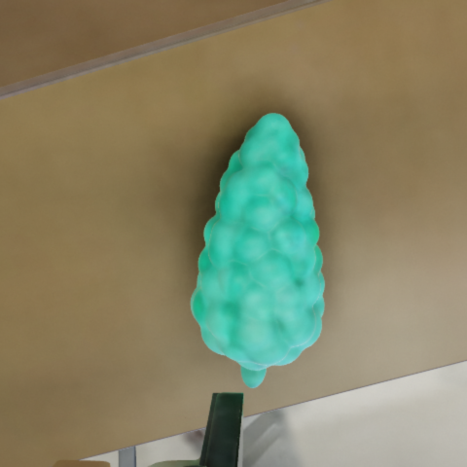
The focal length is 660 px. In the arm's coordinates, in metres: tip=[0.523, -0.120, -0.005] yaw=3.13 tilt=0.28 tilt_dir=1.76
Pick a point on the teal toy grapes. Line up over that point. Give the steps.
Teal toy grapes: at (270, 233)
Spot straight below the gripper: (331, 266)
Offset right in the picture ≈ -0.023 m
Offset up in the picture ≈ 0.028 m
Picture right, in the arm's axes = (cos(yaw), sin(yaw)) = (cos(3.13), sin(3.13)) = (-1.000, 0.012)
Picture up, in the arm's axes = (-sin(yaw), cos(yaw)) = (-0.012, -1.000)
Move = offset right * picture right + offset up * picture up = -0.023 * (-1.000, 0.012) + 0.028 * (-0.012, -1.000) = (0.023, -0.028) m
Goal = tip + move = (0.523, -0.120) + (0.023, -0.028) = (0.546, -0.148) m
Distance to move = sqrt(0.023^2 + (-0.028)^2) = 0.036 m
Lined up to begin with (within 0.02 m)? 0.036 >= 0.02, so no
